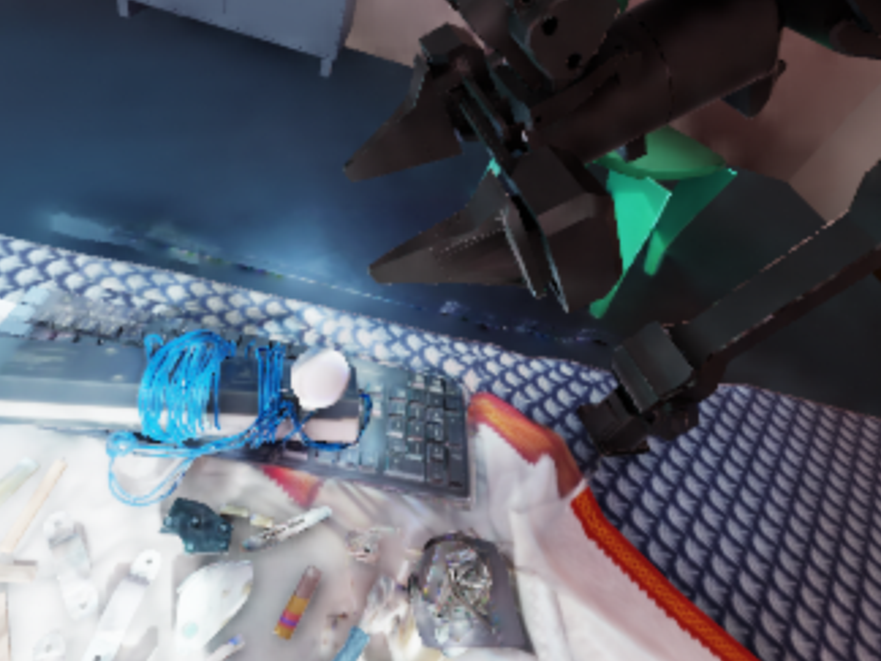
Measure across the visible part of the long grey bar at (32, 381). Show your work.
Actual span ≈ 6.6 cm
Edge pixels: (29, 426), (36, 340)
Span in the image = √((36 − 29)² + (426 − 340)²) = 86 px
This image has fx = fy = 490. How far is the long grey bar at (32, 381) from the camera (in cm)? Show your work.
Depth = focal length × actual span / span in the image = 490 × 6.6 / 86 = 37.6 cm
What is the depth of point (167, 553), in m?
0.382
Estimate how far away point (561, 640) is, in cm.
37.6
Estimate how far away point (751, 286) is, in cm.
42.8
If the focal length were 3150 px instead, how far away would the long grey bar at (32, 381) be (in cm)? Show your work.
Depth = focal length × actual span / span in the image = 3150 × 6.6 / 86 = 241.7 cm
